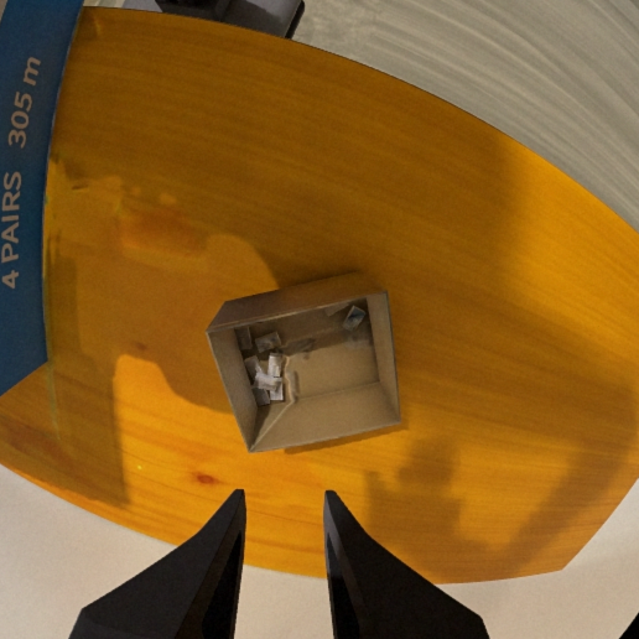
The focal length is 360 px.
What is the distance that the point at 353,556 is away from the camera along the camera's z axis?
0.073 m

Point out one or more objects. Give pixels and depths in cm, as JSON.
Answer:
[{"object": "small cardboard box", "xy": [327, 405], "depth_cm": 33.4}]

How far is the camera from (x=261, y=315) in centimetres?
25.6

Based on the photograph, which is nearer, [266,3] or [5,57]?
[5,57]

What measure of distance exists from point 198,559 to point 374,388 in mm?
290

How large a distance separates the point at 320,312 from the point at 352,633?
10.60 inches

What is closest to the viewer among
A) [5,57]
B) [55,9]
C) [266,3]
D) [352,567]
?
[352,567]

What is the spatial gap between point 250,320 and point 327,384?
13.2cm

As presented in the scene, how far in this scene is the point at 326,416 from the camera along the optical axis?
316 mm

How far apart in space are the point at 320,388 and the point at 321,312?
3.04 inches

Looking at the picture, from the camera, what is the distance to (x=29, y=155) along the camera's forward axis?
0.232m

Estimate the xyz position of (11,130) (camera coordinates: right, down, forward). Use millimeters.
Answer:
(-258, -155, 197)

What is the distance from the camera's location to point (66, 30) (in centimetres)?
21.0

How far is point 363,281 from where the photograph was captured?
285 mm

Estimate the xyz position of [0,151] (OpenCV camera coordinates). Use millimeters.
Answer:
(-261, -133, 193)

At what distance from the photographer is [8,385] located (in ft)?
0.831

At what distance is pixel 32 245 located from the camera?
27.2cm

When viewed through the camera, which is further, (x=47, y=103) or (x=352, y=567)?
(x=47, y=103)
